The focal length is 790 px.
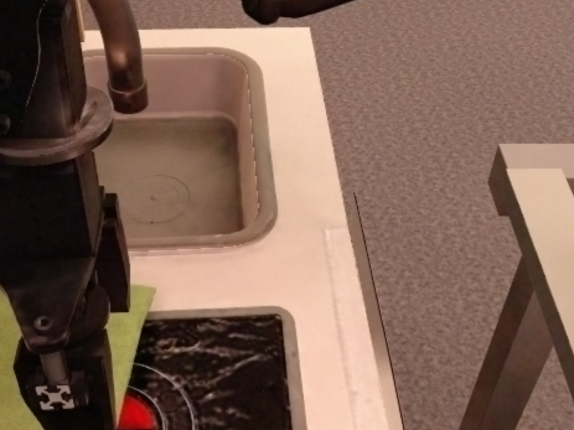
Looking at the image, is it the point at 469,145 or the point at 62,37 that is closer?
the point at 62,37

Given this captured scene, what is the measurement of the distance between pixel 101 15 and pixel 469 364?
945mm

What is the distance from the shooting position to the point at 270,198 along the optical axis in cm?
54.3

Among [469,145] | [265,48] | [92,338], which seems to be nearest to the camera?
[92,338]

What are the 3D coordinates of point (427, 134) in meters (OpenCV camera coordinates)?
(0.294, -0.169, 1.660)

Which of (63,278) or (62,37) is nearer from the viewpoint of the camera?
(62,37)

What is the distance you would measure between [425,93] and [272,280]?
134.9 cm

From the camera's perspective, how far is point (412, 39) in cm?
193.5

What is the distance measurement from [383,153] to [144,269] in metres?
1.159

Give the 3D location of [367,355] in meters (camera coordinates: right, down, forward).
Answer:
(0.047, 0.081, 0.457)

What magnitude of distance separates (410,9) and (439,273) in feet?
3.022

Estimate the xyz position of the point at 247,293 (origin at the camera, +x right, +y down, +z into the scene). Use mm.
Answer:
(-25, 48, 487)

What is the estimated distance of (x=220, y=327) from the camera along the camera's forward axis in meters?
0.462

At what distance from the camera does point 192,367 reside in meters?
0.441

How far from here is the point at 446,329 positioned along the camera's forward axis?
1286 mm

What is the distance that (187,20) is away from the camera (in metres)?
1.965

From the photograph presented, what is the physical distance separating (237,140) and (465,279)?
78.2 cm

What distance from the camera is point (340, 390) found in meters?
0.438

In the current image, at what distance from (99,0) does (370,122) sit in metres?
1.275

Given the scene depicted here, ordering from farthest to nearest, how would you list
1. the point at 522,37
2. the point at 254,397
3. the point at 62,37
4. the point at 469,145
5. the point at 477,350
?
the point at 522,37 → the point at 469,145 → the point at 477,350 → the point at 254,397 → the point at 62,37

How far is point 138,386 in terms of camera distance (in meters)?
0.430

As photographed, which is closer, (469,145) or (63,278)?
(63,278)

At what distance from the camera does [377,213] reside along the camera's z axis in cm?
147.8
